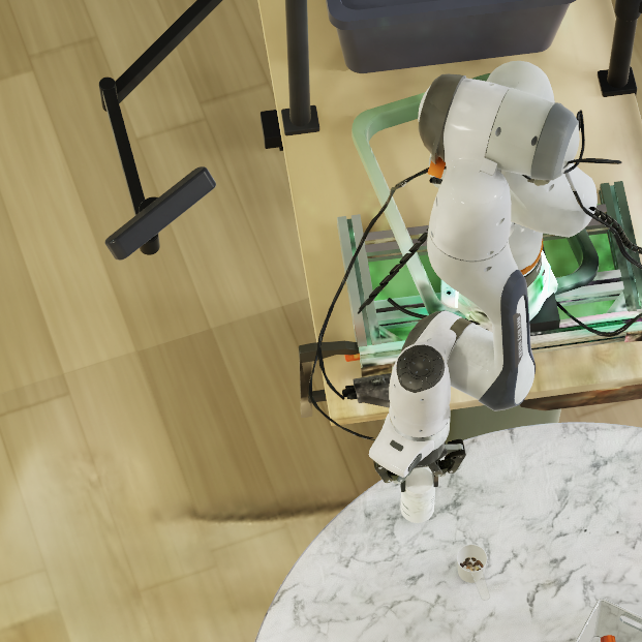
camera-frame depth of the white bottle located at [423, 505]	3.80m
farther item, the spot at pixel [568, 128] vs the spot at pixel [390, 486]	the spot at pixel [390, 486]
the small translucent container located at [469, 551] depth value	3.83m
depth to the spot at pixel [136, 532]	4.68m
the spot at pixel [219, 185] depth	5.07m
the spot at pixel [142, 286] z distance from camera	4.95m
